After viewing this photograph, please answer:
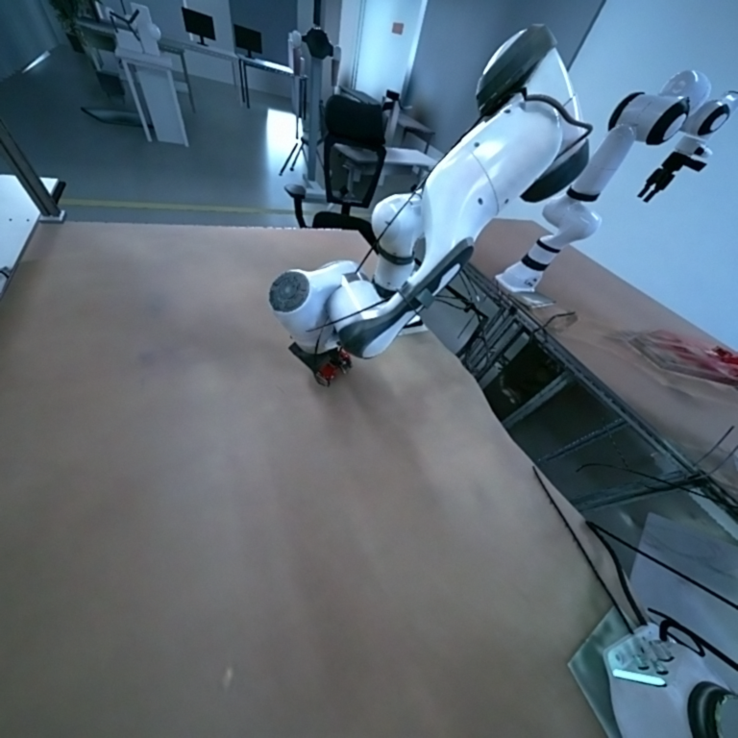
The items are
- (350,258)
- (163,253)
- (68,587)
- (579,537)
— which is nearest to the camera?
(68,587)

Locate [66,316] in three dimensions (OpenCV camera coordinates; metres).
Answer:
(-0.788, -0.137, 0.672)

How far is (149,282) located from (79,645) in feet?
2.79

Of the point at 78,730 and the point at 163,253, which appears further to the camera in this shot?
the point at 163,253

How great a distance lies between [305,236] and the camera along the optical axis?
121.2cm

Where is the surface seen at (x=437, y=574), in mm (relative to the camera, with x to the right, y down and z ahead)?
(132, 395, 497)

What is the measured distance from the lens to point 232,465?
1.763 feet

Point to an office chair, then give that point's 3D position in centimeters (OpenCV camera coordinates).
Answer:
[364,163], at (-3.3, -154.9, 194.7)

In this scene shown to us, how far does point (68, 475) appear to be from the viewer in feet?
1.54

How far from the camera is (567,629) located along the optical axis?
1.596ft

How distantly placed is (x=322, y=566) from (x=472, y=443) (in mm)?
459

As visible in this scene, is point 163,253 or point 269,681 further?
point 163,253

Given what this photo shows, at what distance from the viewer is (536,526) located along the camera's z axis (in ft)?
1.96

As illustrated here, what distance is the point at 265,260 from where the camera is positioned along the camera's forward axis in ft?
3.35

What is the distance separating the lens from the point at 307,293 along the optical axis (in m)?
0.39

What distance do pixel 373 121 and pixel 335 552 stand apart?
2361 millimetres

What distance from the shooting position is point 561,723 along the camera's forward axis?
409 mm

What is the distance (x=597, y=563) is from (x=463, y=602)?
346 millimetres
